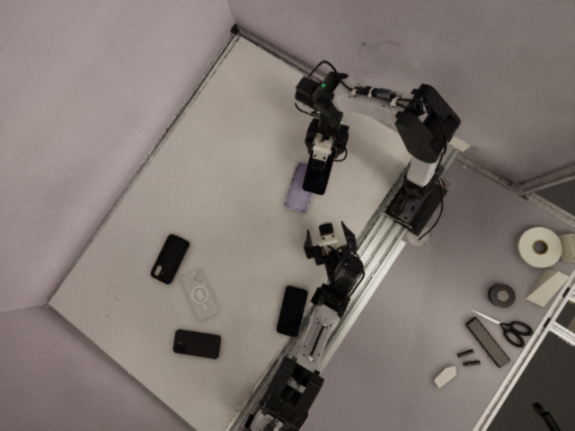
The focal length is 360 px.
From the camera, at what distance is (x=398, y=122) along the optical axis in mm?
647

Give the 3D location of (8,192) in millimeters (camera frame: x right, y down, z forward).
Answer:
(-651, -53, 830)

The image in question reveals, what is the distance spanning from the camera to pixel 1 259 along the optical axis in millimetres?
927

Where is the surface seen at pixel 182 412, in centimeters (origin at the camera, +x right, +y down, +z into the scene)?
(-31.9, 60.1, 108.5)

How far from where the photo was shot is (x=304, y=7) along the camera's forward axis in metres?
0.915

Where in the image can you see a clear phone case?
(195, 288)

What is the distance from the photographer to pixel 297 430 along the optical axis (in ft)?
3.473

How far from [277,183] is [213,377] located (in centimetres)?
63.0

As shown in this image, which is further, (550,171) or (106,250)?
(106,250)

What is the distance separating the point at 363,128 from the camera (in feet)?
3.692

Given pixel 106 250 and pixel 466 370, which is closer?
pixel 466 370

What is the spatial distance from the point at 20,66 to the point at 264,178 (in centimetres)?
65.6

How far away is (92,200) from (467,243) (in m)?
1.139

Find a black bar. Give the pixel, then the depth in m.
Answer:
(480,331), 0.995 m

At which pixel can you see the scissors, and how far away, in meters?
(514, 331), 0.990 meters

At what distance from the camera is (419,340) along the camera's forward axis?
1023mm

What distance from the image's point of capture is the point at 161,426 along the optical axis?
3.326ft

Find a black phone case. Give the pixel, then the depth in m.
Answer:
(171, 257), 1.140 m

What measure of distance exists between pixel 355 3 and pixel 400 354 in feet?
3.015

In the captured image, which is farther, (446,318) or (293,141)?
(293,141)

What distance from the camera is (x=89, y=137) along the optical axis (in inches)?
37.26
